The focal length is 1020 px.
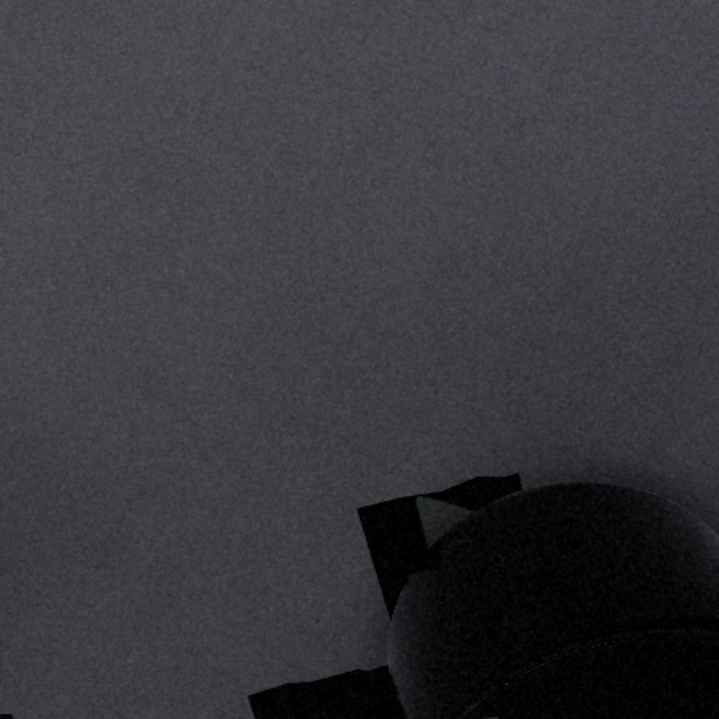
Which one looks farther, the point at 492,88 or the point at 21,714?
the point at 21,714

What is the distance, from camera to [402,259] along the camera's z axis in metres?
0.281

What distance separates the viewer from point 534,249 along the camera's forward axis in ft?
0.919

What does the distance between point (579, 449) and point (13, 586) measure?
0.589ft

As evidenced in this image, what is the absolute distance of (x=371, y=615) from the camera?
32.2 cm

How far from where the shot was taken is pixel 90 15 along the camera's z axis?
257mm

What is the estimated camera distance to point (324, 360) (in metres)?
0.291

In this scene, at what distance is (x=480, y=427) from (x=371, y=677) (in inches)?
3.71

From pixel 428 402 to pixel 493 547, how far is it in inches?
1.93

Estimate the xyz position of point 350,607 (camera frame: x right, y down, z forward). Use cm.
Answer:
(-0.3, 7.8, 32.1)

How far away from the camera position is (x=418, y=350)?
29.0 centimetres

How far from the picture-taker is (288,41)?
0.854 ft

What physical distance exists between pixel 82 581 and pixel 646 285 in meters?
0.191

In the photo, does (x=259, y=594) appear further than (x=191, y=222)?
Yes

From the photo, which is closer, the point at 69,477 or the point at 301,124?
the point at 301,124

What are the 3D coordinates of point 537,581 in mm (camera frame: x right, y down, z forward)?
(42, 53, 245)

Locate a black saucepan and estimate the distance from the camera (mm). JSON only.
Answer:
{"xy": [474, 615], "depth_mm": 247}

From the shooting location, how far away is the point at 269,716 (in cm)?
33.5
